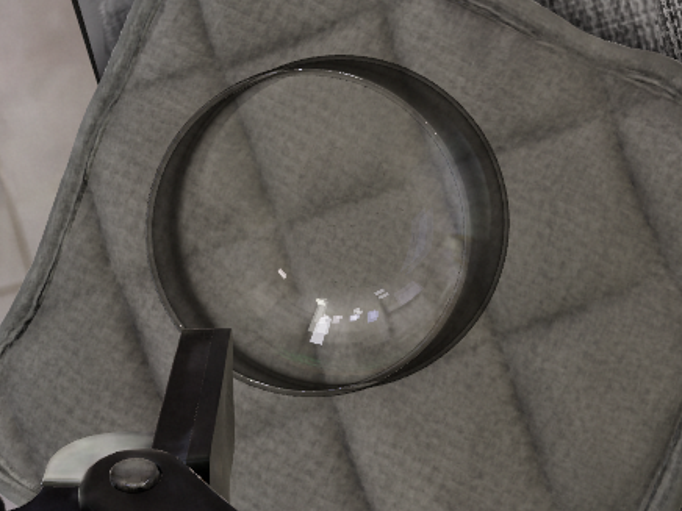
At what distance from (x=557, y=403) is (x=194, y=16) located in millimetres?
162

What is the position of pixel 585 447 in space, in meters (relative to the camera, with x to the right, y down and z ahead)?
(0.072, 0.056, 0.330)

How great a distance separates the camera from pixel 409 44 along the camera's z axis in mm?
329

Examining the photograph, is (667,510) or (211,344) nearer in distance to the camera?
(211,344)

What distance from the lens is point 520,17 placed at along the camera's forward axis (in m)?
0.325

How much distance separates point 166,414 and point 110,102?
225 millimetres

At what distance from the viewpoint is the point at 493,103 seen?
327 millimetres

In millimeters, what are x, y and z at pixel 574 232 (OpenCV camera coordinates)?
(69, -7, 326)

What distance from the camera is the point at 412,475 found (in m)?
0.336

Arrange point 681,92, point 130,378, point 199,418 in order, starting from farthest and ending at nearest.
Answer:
point 130,378 → point 681,92 → point 199,418

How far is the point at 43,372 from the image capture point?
0.347 metres

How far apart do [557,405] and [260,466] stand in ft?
0.303

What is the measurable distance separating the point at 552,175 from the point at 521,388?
0.211ft

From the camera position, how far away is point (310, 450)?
340 mm

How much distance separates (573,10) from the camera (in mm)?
333

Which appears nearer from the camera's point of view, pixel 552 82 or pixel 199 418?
pixel 199 418

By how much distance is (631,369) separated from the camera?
32.7 centimetres
